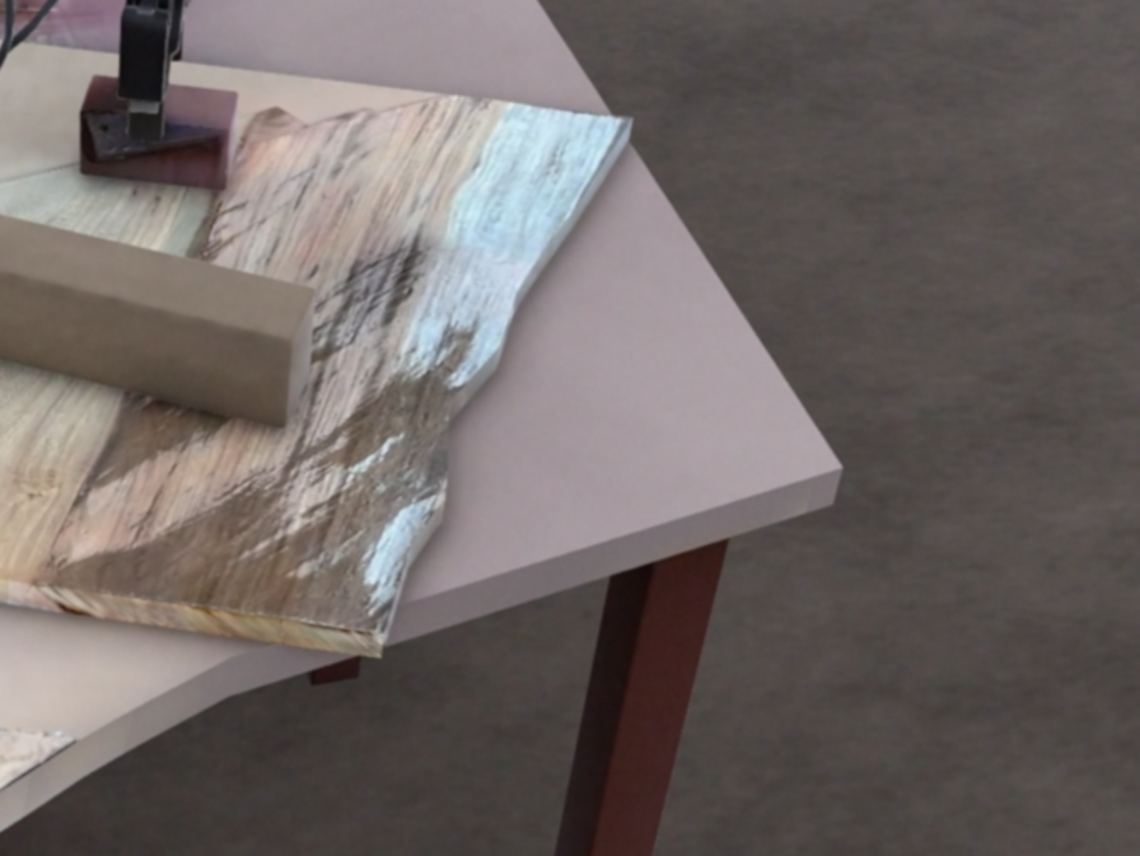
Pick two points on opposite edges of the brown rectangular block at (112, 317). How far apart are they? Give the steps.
Physical size ≈ 8.1 cm
Opposite edges: (97, 383), (130, 244)
Size in pixels = √((130 - 97)² + (383 - 244)²) = 143 px
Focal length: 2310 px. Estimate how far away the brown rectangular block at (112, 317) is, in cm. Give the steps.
Distance from the camera = focal length × physical size / size in pixels = 2310 × 8.1 / 143 = 130.8 cm
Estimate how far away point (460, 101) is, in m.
1.586
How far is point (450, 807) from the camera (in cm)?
216.3
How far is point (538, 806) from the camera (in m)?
2.175
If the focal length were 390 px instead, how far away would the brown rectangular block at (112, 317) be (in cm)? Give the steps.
Distance from the camera = focal length × physical size / size in pixels = 390 × 8.1 / 143 = 22.1 cm
